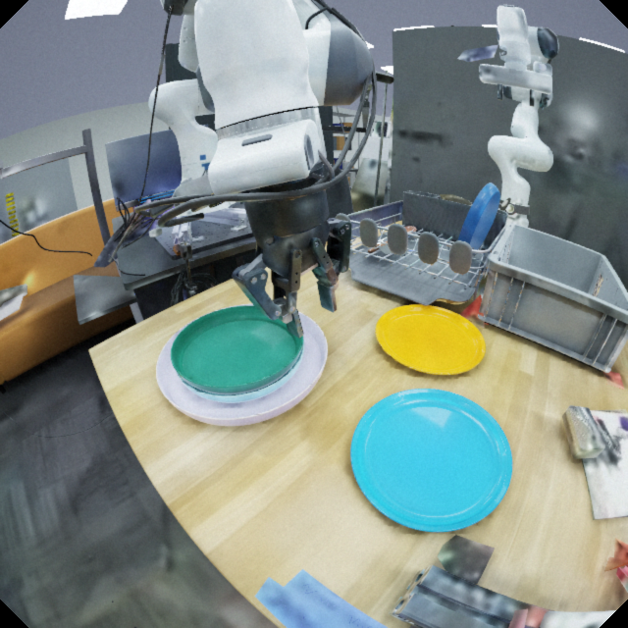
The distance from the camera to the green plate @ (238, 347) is 15.8 in.
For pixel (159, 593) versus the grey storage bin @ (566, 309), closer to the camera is the grey storage bin @ (566, 309).
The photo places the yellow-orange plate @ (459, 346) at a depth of 16.1 in.
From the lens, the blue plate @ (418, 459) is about 10.3 in away.
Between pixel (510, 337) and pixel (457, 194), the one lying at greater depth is pixel (457, 194).
